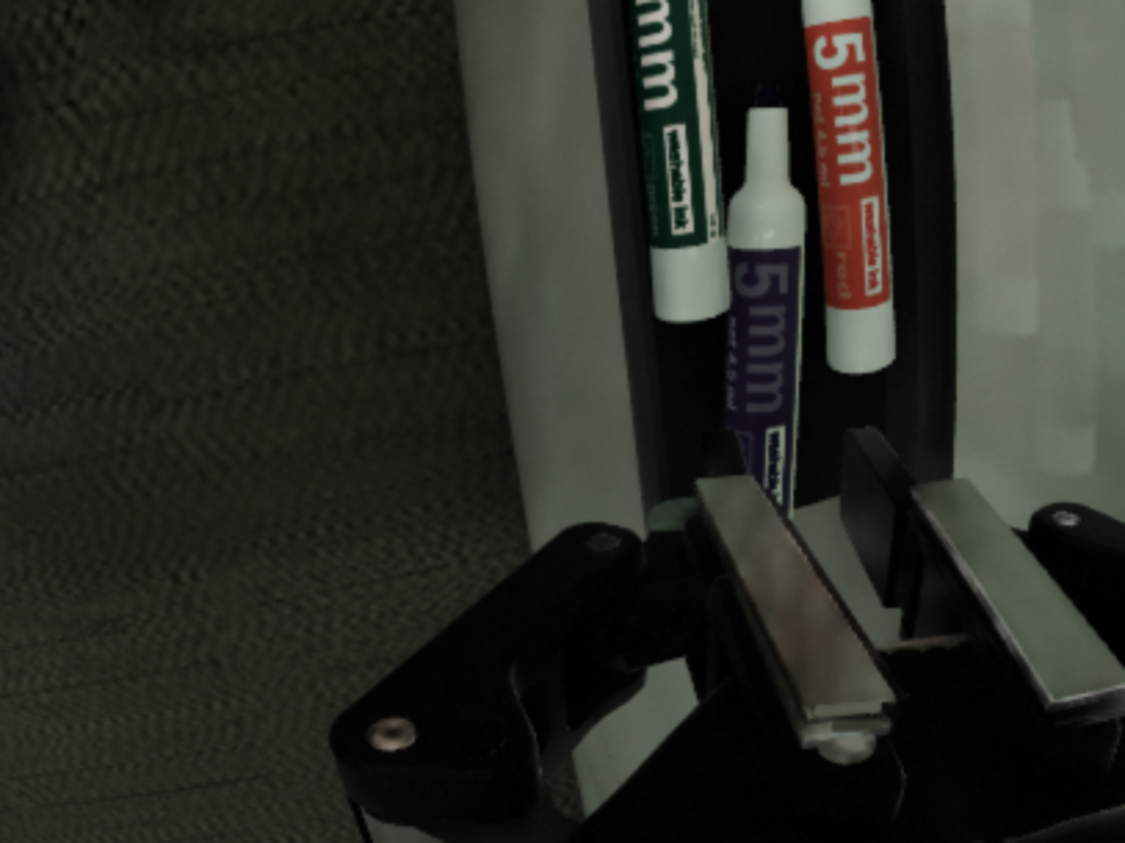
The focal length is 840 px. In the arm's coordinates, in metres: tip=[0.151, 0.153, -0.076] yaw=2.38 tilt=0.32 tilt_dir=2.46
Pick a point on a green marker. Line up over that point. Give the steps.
Green marker: pixel (689, 189)
Going straight down, the gripper lands at: (760, 450)
Offset right in the image ≈ -0.017 m
Offset up in the image ≈ 0.058 m
Image right, in the arm's axes = (cos(yaw), sin(yaw)) = (cos(2.38), sin(2.38)) = (-0.724, 0.690)
Image up, in the arm's axes = (-sin(yaw), cos(yaw)) = (-0.690, -0.724)
Move = offset right · image right + offset up · image up = -0.017 · (-0.724, 0.690) + 0.058 · (-0.690, -0.724) = (-0.028, -0.054) m
New position = tip + move = (0.151, 0.153) + (-0.028, -0.054) = (0.123, 0.099) m
Length of the move = √((-0.028)² + (-0.054)²) = 0.061 m
Lined up to begin with (within 0.02 m)? 0.061 ≥ 0.02, so no
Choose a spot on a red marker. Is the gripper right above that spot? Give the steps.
Red marker: pixel (847, 203)
Going straight down, the gripper lands at: (760, 450)
Offset right in the image ≈ 0.021 m
Offset up in the image ≈ 0.055 m
Image right, in the arm's axes = (cos(yaw), sin(yaw)) = (cos(2.38), sin(2.38)) = (-0.724, 0.690)
Image up, in the arm's axes = (-sin(yaw), cos(yaw)) = (-0.690, -0.724)
Move = offset right · image right + offset up · image up = 0.021 · (-0.724, 0.690) + 0.055 · (-0.690, -0.724) = (-0.053, -0.025) m
New position = tip + move = (0.151, 0.153) + (-0.053, -0.025) = (0.098, 0.128) m
Length of the move = √((-0.053)² + (-0.025)²) = 0.059 m
Lined up (within 0.02 m)? 0.059 ≥ 0.02, so no
